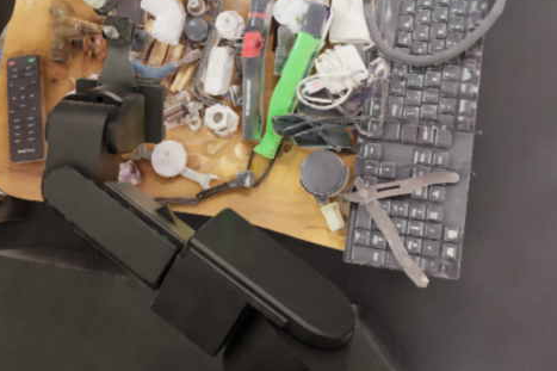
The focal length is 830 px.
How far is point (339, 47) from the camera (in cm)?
95.2
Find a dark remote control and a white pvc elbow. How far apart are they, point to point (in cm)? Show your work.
Dark remote control: pixel (22, 129), depth ≈ 105.1 cm
White pvc elbow: pixel (174, 22), depth ≈ 101.3 cm
Difference across the image ≈ 23.6 cm
Depth difference = 105.1 − 101.3 = 3.8 cm
Distance = √(difference across the image² + depth difference²) = √(23.6² + 3.8²) = 23.9 cm
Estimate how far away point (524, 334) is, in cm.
113.6
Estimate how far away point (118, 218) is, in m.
0.79
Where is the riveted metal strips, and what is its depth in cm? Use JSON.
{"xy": [429, 178], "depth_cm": 93.0}
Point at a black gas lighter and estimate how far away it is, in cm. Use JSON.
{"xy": [265, 4], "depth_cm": 99.7}
